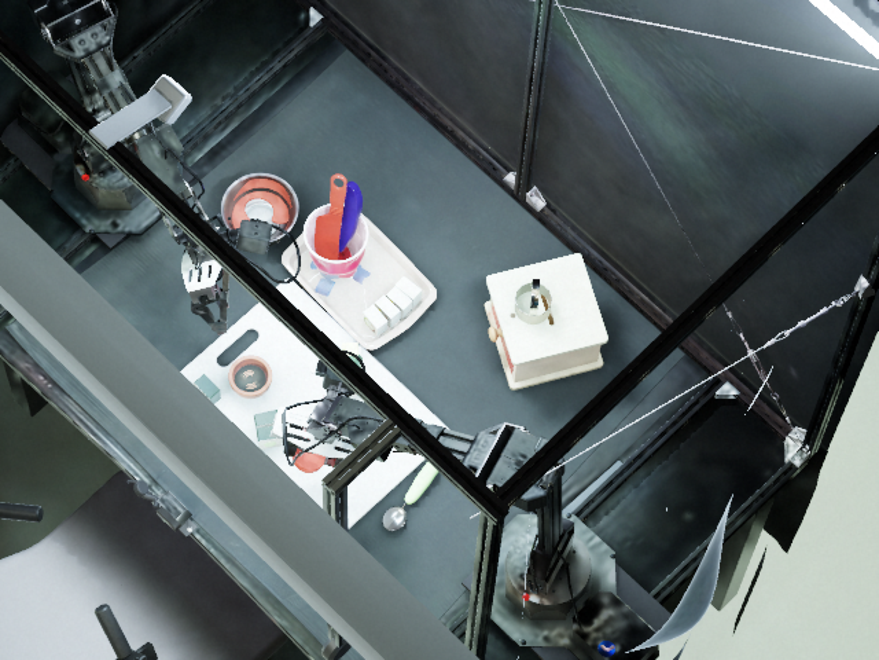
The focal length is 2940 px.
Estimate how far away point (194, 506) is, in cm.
443.7
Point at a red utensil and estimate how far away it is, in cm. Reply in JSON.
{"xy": [323, 234], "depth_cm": 452.4}
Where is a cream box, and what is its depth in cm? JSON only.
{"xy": [522, 366], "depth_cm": 446.0}
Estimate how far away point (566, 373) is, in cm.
452.2
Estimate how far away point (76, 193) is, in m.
4.605
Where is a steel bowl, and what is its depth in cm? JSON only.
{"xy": [252, 206], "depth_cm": 462.7}
